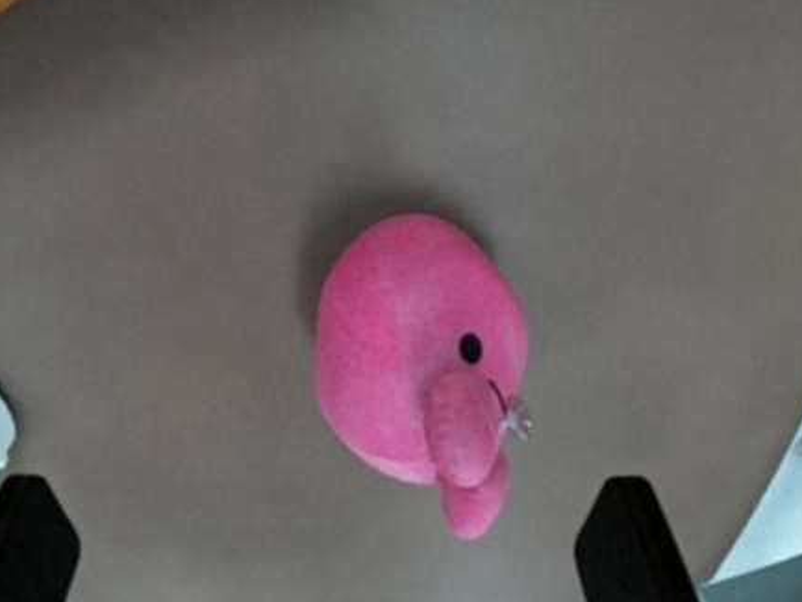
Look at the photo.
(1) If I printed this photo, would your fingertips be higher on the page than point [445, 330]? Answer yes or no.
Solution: no
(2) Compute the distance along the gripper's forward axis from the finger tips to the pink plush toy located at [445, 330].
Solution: about 20 cm
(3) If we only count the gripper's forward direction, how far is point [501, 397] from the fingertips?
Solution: about 19 cm
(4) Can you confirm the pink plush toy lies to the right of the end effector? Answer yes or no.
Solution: yes
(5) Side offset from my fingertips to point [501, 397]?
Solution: 10 cm right
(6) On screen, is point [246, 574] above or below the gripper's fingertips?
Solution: below
